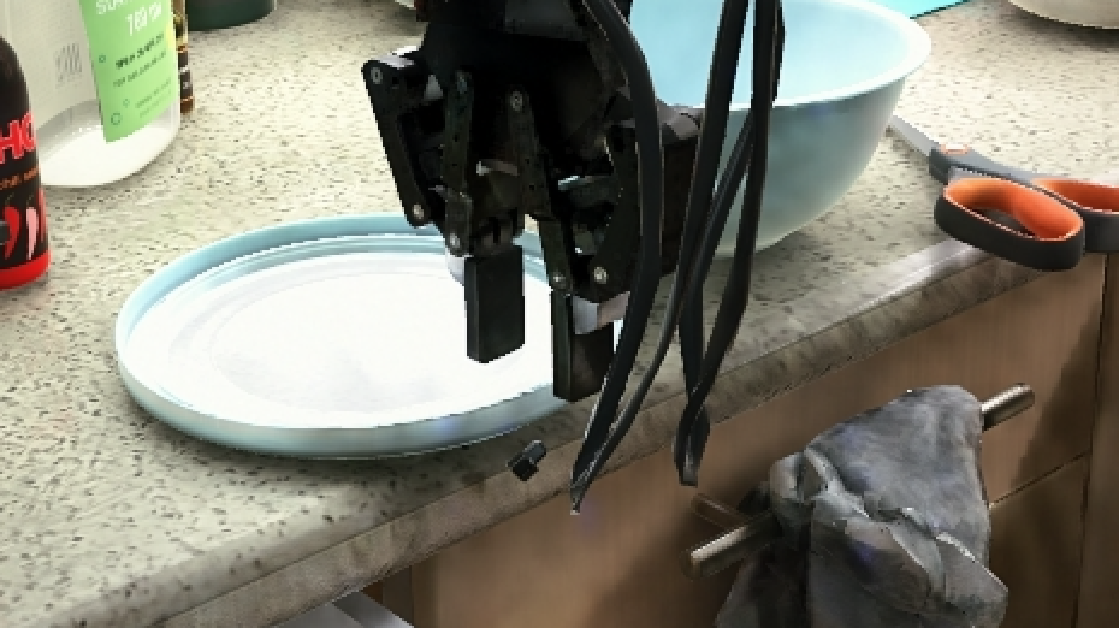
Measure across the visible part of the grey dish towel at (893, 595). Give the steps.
Actual span ~ 11.1 cm
Edge pixels: (714, 621), (1000, 581)
Span in the image = sqrt((1000 - 714)**2 + (621 - 581)**2) = 289 px
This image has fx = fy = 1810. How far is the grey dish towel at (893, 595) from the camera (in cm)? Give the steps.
Depth = focal length * actual span / span in the image = 1810 * 11.1 / 289 = 69.5 cm
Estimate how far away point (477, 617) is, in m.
0.668
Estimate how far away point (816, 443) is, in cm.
71.7
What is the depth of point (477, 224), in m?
0.593
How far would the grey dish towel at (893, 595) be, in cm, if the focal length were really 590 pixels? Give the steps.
Depth = focal length * actual span / span in the image = 590 * 11.1 / 289 = 22.7 cm
